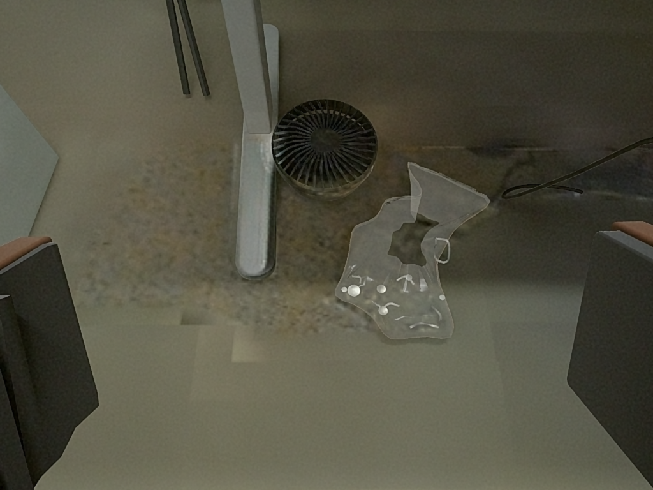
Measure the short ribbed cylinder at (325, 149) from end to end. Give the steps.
Physical span ≈ 21.3 cm
Endpoints: (287, 111), (360, 184)
Span in the image = √((360 − 287)² + (184 − 111)²) = 103 px
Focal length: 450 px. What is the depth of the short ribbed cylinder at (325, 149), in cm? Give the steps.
Distance = focal length × physical span / span in the image = 450 × 21.3 / 103 = 93.1 cm
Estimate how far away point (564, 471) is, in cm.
69.1
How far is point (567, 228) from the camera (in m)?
0.889
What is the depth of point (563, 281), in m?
0.836
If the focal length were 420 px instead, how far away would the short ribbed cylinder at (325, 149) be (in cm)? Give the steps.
Distance = focal length × physical span / span in the image = 420 × 21.3 / 103 = 86.9 cm
